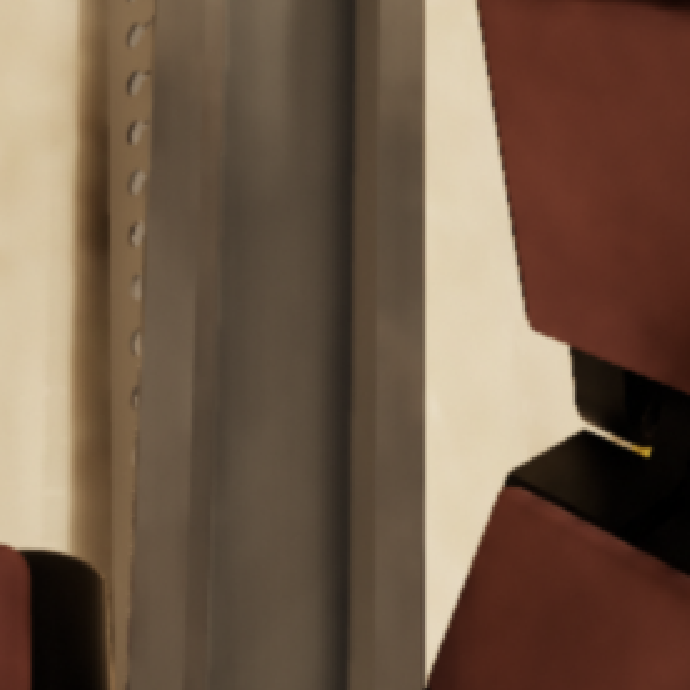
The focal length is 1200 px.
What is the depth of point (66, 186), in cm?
24.5
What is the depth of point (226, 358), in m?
0.104
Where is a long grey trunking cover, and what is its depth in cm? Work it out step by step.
Pixel: (336, 406)
Opposite edges: (140, 309), (424, 309)
Apparent span = 424 - 140 = 284 px
Real span: about 2.3 cm
Distance from the camera = focal length * real span / apparent span = 1200 * 2.3 / 284 = 9.7 cm
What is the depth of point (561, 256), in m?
0.088
